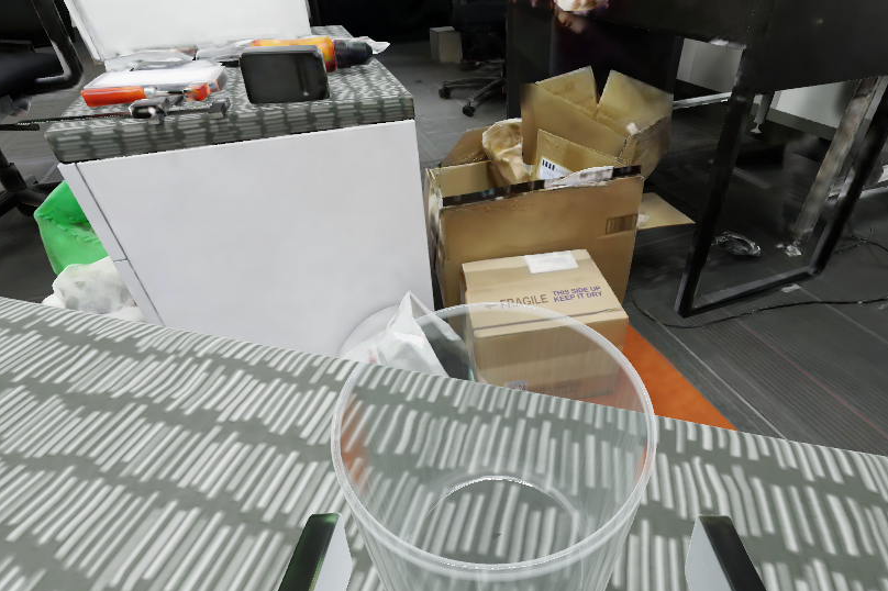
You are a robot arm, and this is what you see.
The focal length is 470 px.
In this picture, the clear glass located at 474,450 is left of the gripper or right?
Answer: Left.
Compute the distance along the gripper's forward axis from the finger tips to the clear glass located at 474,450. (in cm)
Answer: Approximately 5.4 centimeters.
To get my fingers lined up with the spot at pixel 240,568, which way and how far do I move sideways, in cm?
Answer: 9.9 centimeters left.
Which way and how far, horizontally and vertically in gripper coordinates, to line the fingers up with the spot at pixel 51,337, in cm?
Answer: 26.0 centimeters left, then 3.7 centimeters down.
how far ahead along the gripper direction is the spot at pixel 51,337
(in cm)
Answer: Approximately 14.0 centimeters.
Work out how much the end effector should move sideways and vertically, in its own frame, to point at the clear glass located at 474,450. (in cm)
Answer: 1.5 centimeters left, then 3.8 centimeters down.
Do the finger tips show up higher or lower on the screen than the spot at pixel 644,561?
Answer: Higher.
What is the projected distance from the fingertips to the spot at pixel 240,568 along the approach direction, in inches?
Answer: Approximately 0.8 inches.
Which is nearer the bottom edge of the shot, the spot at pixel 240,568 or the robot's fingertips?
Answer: The spot at pixel 240,568.
